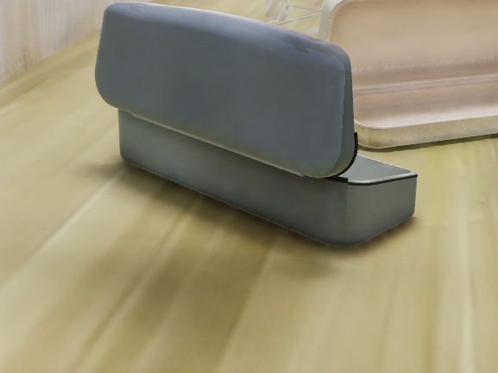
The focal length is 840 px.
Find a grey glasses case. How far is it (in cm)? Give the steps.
Location: (185, 100)
Opposite edges: (98, 49), (416, 179)
Apparent size = √((416 − 98)² + (179 − 49)²) = 344 px
Real size ≈ 16.8 cm
Distance from the camera = focal length × real size / apparent size = 840 × 16.8 / 344 = 41.0 cm
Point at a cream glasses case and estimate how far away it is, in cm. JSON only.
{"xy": [438, 79], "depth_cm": 55.5}
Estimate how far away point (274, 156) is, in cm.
35.1
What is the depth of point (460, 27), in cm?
55.8
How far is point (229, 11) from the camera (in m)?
0.817
